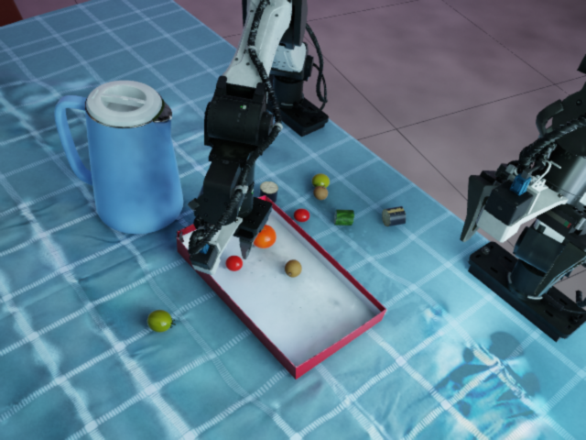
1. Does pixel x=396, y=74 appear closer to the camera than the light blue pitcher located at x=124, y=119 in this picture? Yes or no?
No.
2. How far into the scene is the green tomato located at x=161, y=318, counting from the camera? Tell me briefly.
I'd estimate 97.4 centimetres.
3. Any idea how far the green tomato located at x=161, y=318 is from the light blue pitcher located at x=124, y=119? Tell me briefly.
~29.9 centimetres
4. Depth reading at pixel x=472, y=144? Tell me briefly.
239.0 centimetres.
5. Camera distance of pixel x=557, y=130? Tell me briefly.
I'd estimate 52.0 centimetres.
